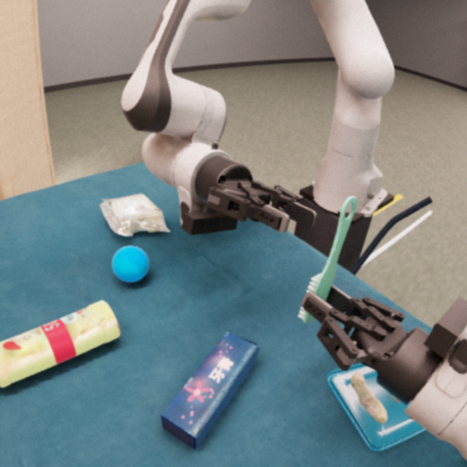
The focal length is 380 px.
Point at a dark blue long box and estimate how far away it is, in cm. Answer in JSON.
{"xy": [185, 421], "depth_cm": 37.3}
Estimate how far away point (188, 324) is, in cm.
55.7
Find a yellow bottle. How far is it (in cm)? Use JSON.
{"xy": [101, 326], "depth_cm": 48.5}
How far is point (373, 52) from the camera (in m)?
0.62
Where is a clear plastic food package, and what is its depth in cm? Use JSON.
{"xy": [134, 212], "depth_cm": 76.3}
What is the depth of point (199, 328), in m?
0.55
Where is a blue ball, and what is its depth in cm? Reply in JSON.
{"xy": [135, 267], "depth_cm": 60.5}
